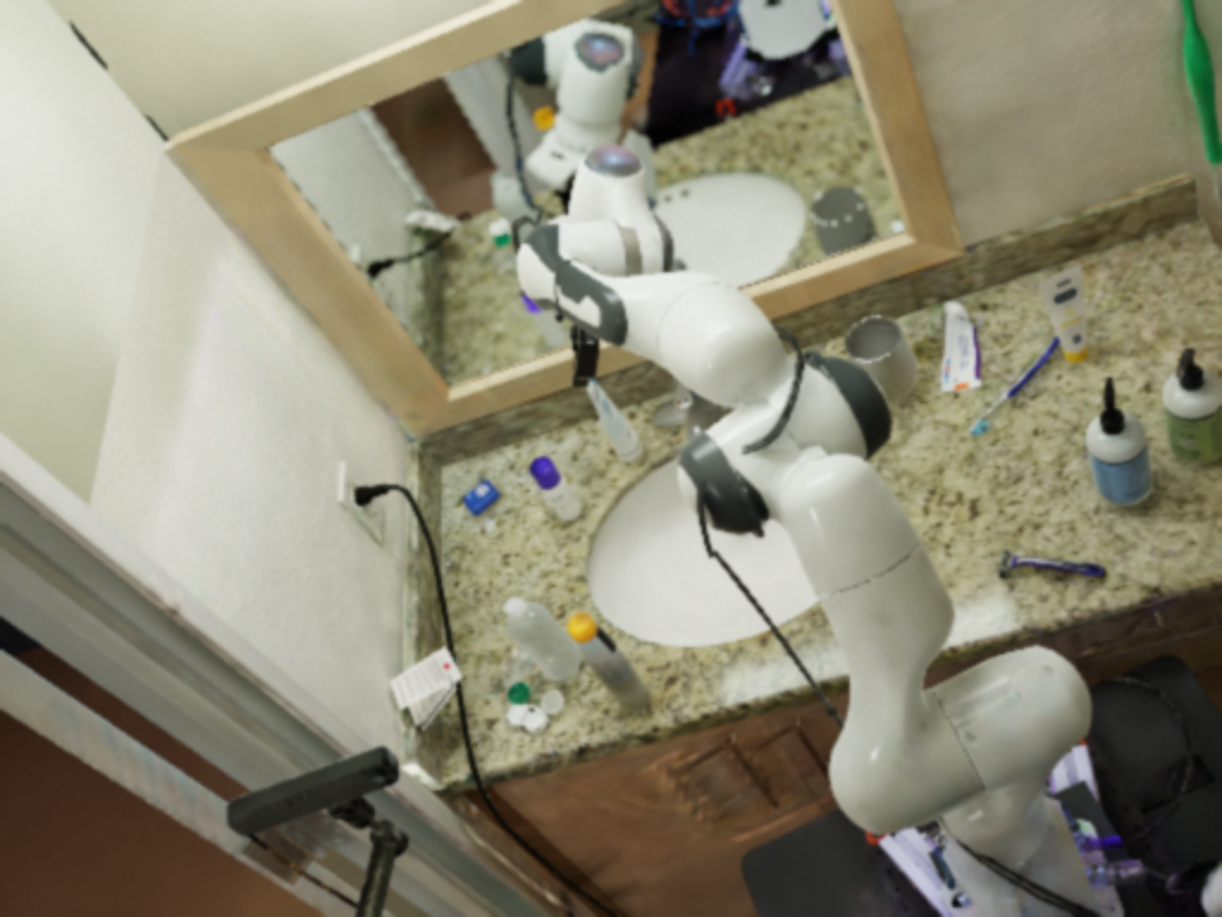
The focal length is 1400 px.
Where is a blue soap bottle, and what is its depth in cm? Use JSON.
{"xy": [1132, 469], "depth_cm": 166.1}
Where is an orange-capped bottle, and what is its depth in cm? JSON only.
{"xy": [602, 655], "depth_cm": 172.7}
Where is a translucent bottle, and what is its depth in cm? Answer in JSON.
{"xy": [562, 650], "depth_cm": 185.6}
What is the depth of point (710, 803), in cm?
204.5
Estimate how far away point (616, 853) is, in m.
2.151
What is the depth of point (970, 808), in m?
1.393
